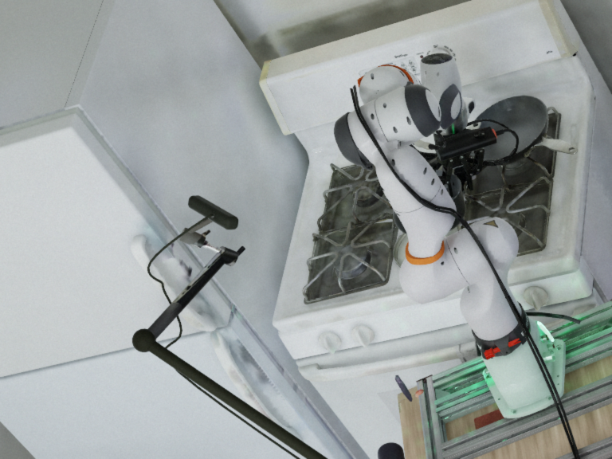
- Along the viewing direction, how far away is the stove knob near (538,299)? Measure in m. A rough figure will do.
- approx. 4.3 m
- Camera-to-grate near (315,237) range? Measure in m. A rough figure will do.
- approx. 4.7 m
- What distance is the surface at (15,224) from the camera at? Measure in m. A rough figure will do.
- approx. 4.3 m
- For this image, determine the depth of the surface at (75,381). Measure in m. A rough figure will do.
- approx. 4.7 m
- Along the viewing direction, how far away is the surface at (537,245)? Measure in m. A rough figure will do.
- approx. 4.4 m
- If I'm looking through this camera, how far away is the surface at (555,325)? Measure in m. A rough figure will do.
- approx. 4.2 m
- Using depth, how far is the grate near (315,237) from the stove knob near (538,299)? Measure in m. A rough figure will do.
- approx. 0.6 m
